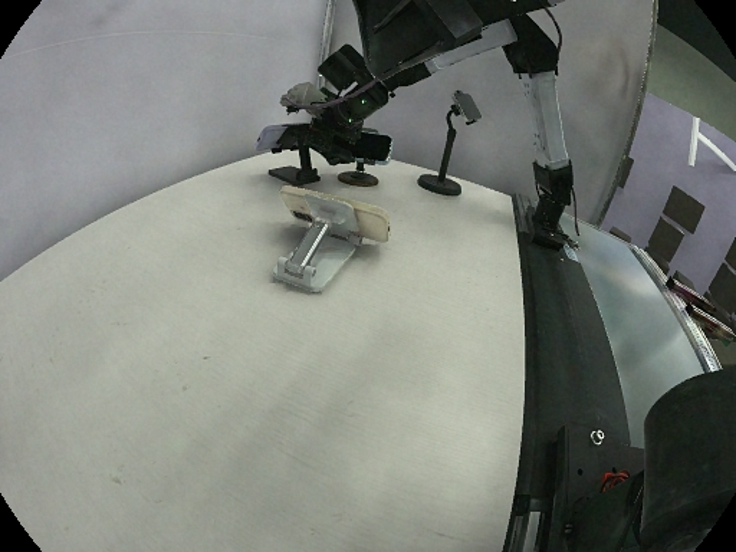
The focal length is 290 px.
Of the black folding phone stand at (292, 173) and the spot at pixel (416, 397), the camera is closer to the spot at pixel (416, 397).
Measured from the camera, the spot at pixel (500, 137) is 30.5 inches away.
Going straight from the black folding phone stand at (292, 173) to the spot at pixel (539, 371) covers 23.5 inches.
The distance separating the spot at pixel (500, 137) and the spot at pixel (519, 411) is roughly 32.6 inches.
Relative to the camera, the spot at pixel (459, 5) sits at a depth of 2.6 inches.
The spot at pixel (283, 99) lies at roughly 16.6 inches from the camera.
The range from the camera to the spot at pixel (519, 411) is 8.6 inches.
